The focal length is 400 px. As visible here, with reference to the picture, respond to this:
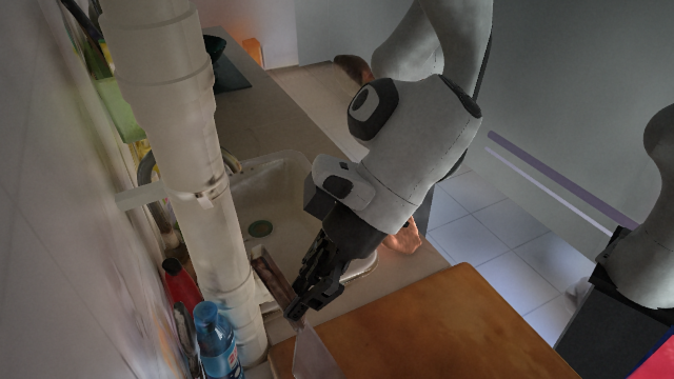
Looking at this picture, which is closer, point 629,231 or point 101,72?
point 101,72

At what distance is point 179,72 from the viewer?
37.6cm

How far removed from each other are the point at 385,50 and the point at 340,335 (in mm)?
601

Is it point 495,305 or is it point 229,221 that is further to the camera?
point 495,305

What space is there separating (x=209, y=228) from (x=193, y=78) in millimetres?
203

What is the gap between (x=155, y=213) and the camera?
0.735 metres

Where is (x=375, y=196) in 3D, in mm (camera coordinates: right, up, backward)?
(42, -8, -445)

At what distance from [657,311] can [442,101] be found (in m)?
0.730

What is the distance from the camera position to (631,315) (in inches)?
32.73

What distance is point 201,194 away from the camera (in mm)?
466

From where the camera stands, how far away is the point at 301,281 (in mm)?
547

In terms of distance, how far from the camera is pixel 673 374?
52.17 inches

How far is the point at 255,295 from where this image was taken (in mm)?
649

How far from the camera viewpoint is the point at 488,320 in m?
0.780

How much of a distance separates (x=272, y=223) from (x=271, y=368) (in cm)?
50.3

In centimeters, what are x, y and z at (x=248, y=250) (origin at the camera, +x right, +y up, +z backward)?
(-24.1, -16.4, -109.1)

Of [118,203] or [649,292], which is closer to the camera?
[118,203]
